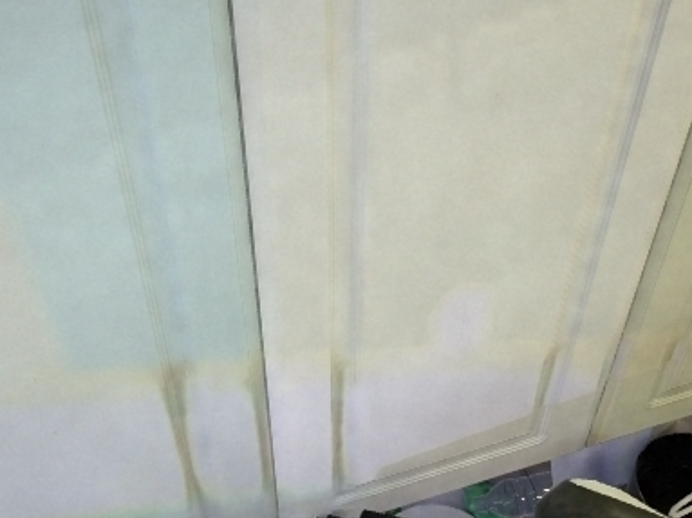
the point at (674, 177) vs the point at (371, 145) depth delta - 0.170 meters
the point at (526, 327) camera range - 0.972 meters
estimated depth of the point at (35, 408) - 0.802 meters
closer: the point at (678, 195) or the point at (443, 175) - the point at (443, 175)
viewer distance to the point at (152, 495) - 0.956 meters
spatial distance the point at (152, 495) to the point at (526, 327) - 0.398 meters
